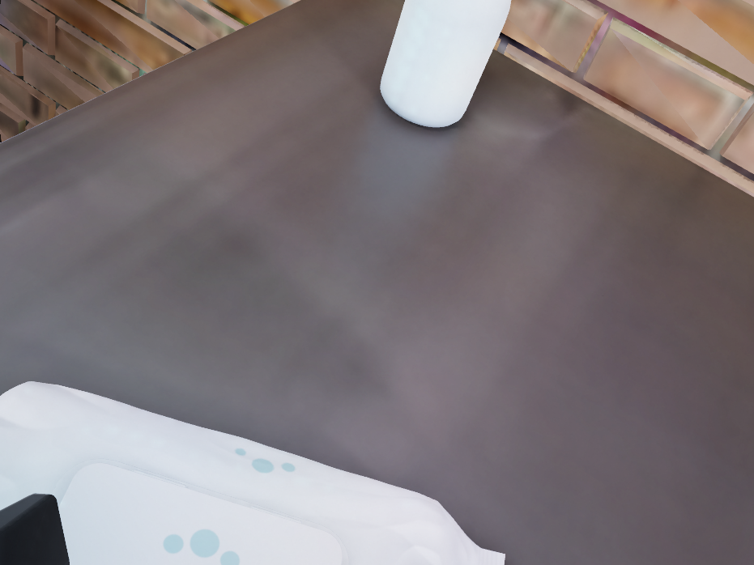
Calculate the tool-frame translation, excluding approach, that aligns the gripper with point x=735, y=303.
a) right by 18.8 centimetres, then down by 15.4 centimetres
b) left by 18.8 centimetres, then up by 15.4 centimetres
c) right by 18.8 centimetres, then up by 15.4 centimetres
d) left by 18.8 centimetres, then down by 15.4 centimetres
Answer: a
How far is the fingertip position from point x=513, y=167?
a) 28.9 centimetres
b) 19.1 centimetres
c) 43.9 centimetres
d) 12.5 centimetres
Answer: c
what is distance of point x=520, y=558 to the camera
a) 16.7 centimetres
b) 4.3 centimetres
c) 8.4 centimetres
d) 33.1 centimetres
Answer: d
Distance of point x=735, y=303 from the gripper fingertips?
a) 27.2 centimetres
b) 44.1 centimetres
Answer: b
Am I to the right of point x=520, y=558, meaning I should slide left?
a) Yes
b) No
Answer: b
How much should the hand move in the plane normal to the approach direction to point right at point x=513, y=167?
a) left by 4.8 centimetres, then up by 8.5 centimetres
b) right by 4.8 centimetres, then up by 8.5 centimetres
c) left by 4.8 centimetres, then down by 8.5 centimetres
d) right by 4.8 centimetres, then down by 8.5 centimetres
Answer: d
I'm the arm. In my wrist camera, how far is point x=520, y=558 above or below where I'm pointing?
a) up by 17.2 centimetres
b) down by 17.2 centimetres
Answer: b
